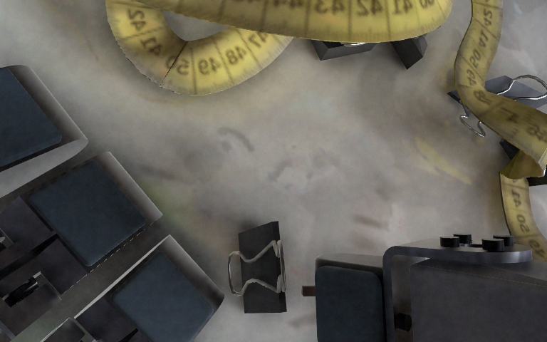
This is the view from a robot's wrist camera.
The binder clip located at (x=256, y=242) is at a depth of 10.6 cm.
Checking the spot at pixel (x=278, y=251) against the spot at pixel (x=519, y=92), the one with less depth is the spot at pixel (x=278, y=251).
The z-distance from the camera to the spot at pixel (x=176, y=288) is 8.6 cm.
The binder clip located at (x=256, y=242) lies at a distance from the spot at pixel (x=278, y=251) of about 1.3 cm.
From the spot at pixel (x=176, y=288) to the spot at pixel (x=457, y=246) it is 6.8 cm.
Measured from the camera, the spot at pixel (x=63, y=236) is 7.8 cm away.
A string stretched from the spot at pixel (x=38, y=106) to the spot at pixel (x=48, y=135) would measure 1.0 cm.
